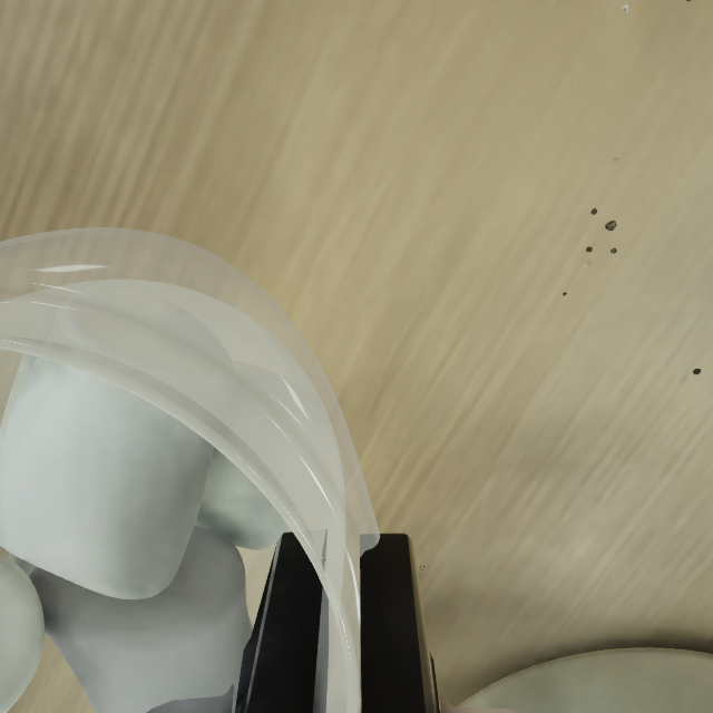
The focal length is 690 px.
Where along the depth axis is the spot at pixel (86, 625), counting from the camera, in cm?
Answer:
10.1 cm.
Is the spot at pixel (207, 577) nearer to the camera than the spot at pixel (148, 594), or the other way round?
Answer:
The closer one is the spot at pixel (148, 594).
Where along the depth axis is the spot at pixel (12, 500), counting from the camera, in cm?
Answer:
8.1 cm from the camera.
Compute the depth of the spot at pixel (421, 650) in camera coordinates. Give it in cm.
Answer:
It's 7.2 cm away.
